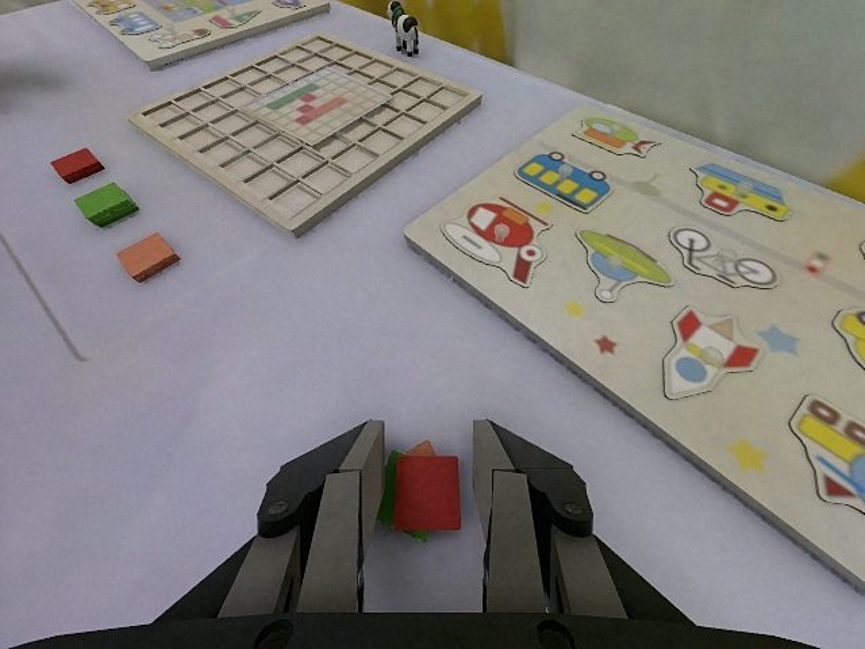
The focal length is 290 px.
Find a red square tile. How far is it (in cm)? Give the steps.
Pixel: (434, 495)
Edges: (394, 492), (459, 492)
Apparent size = 459 - 394 = 65 px
Real size ≈ 2.6 cm
Depth = focal length × real size / apparent size = 290 × 2.6 / 65 = 11.6 cm
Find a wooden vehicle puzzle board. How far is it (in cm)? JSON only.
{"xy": [708, 426], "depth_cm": 13.0}
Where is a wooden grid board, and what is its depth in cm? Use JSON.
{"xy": [241, 152], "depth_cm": 22.4}
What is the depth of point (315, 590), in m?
0.043
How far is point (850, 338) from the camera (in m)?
0.149
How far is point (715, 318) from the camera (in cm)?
15.4
